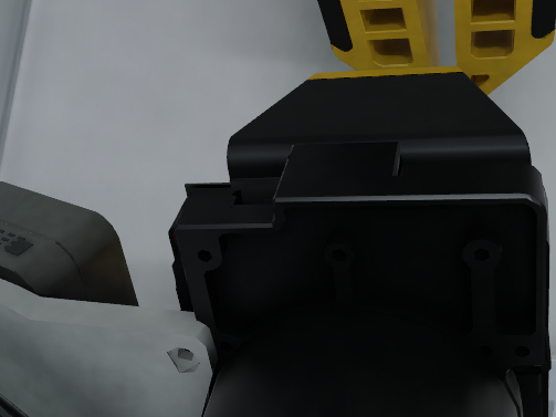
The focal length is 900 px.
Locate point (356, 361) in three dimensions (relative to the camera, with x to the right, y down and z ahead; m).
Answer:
(0.012, 0.024, 0.142)

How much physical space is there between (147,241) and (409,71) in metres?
0.214

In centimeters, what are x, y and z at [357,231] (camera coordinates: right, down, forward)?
(1.3, 0.4, 14.8)

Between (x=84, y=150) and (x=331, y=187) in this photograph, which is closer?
(x=331, y=187)

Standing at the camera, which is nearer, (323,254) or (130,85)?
(323,254)

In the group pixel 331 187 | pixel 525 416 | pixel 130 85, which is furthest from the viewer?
pixel 130 85

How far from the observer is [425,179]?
5.54 inches

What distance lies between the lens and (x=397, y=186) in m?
0.140

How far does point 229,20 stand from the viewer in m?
0.388

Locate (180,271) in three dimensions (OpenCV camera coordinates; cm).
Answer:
(-1.7, 1.1, 16.4)

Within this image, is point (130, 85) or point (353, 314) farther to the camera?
point (130, 85)

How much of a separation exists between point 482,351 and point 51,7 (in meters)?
0.313

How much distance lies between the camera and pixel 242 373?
0.151m

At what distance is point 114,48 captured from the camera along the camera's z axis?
40.2cm

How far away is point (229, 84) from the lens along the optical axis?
387 mm

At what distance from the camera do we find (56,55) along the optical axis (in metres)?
0.408

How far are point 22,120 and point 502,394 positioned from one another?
1.016 ft

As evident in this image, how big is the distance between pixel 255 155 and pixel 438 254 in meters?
0.051

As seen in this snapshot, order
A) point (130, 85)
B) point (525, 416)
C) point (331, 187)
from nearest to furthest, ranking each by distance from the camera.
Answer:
point (331, 187), point (525, 416), point (130, 85)

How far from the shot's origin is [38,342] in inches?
6.51

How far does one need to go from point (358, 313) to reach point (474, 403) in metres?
0.024

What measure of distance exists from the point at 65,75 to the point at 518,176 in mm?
305

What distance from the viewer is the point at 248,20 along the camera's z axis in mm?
386
